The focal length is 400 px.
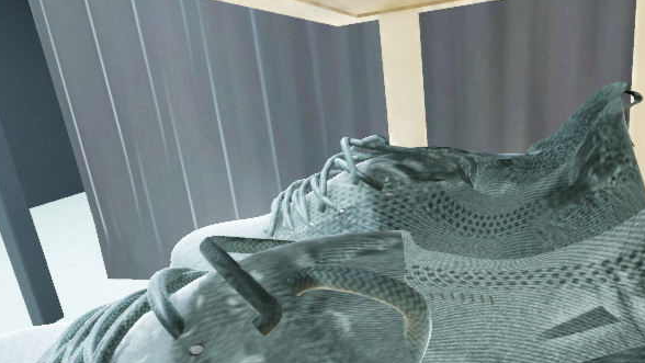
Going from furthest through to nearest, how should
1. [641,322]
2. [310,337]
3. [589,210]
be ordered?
[589,210], [641,322], [310,337]

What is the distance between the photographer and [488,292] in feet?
0.38

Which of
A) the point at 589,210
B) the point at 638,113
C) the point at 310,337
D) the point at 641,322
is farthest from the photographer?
the point at 638,113

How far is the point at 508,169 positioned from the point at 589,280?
135 millimetres

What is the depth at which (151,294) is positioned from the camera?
9.3cm

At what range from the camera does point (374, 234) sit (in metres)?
0.08

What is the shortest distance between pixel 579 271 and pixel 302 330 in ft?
0.24

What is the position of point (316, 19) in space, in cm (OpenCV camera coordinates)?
(-0.3, -9.4, 23.3)

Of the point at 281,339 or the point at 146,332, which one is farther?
the point at 146,332

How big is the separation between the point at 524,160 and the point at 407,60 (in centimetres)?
9.2

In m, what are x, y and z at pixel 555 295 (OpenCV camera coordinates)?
(0.065, 0.032, 0.106)

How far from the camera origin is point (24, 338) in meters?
0.17

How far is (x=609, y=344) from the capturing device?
0.10 meters

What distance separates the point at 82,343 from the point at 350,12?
204 mm

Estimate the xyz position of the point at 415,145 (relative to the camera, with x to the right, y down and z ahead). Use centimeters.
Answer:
(6.1, -2.3, 25.6)

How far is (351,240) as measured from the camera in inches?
3.27

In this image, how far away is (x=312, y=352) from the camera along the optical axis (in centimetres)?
6.9

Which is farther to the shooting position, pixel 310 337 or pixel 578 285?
pixel 578 285

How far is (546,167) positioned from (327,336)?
0.620ft

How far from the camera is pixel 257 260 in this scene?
92 mm

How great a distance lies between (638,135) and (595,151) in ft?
0.23

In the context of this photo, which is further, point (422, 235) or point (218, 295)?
point (422, 235)

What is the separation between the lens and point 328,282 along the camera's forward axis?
0.06m
